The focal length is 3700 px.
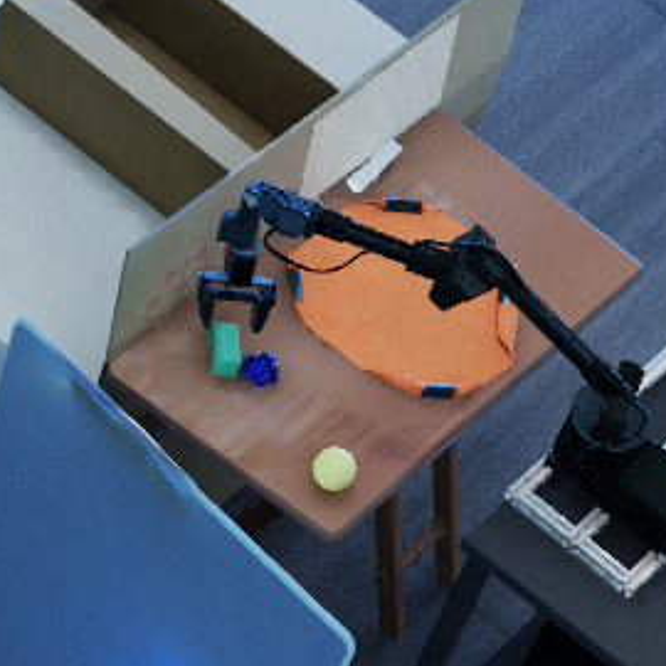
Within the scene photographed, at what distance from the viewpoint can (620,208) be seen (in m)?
5.82

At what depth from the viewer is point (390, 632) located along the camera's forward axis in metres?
5.13

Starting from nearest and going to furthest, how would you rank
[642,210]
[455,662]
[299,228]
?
[299,228] < [455,662] < [642,210]

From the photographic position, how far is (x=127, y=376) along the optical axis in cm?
439.8

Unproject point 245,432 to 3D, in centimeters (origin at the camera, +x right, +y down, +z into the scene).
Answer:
(-10.4, 11.8, 438.8)

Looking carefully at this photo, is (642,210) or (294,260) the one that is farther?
(642,210)

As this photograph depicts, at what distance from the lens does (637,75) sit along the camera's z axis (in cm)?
602.8

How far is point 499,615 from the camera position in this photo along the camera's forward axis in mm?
5224

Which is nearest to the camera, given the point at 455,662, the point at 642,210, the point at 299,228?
the point at 299,228

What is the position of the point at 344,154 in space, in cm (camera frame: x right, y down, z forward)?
(1.4, -22.5, 466.3)

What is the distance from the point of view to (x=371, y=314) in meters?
4.56

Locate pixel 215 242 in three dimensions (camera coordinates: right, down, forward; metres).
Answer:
(-0.142, -0.109, 4.484)

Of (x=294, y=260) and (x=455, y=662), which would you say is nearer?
(x=294, y=260)

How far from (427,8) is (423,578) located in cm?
116.4

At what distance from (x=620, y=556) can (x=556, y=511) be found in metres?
0.09

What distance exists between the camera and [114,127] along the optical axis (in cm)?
471.1

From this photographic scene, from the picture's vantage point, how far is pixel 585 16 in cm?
608.9

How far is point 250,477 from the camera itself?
14.267 ft

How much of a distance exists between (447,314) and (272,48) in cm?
45.5

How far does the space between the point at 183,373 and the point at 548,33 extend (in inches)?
70.18

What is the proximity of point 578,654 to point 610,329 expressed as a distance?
90.7cm

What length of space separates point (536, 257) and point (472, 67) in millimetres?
314
